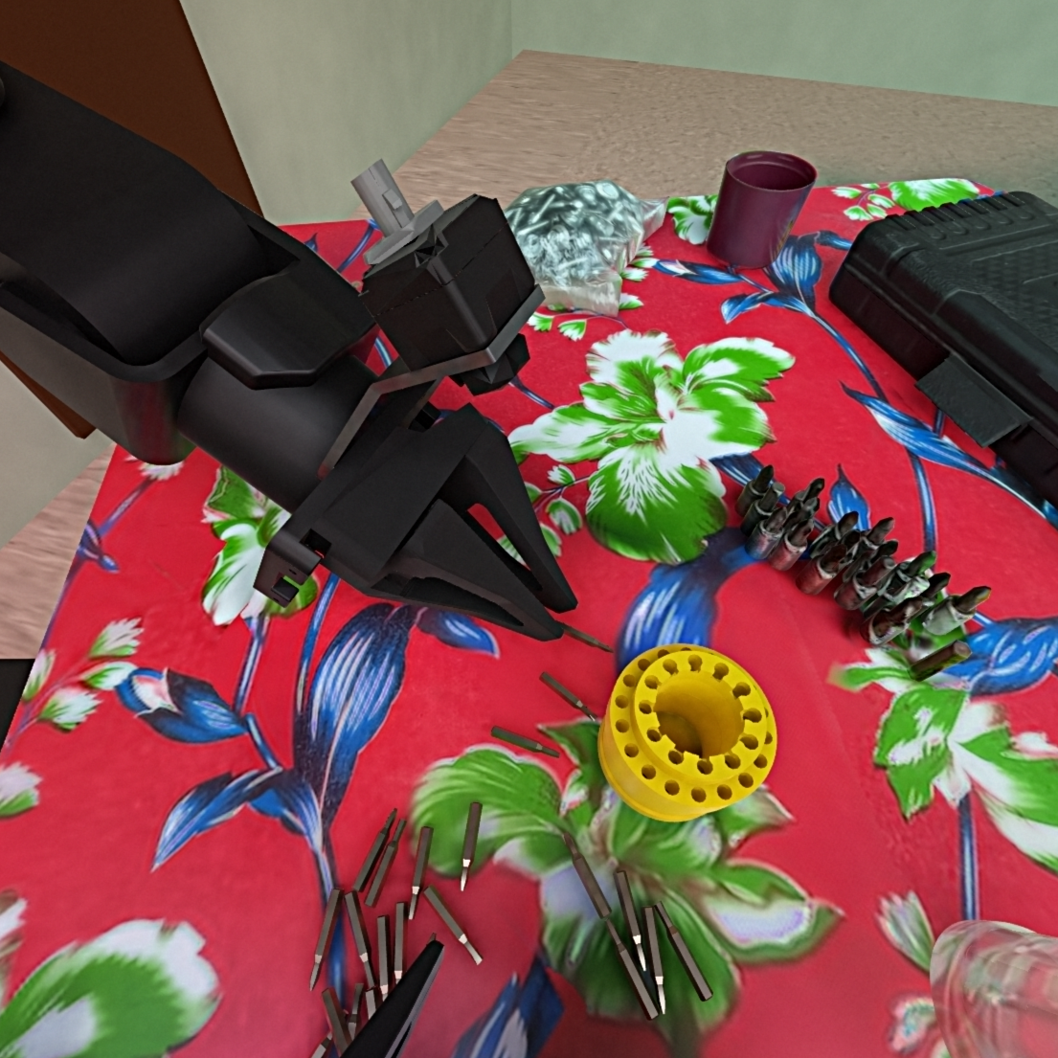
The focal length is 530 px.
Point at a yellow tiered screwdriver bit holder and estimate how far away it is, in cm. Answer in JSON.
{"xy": [675, 736], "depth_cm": 19.7}
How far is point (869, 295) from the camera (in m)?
0.314
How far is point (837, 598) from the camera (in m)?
0.231
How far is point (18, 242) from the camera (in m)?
0.130
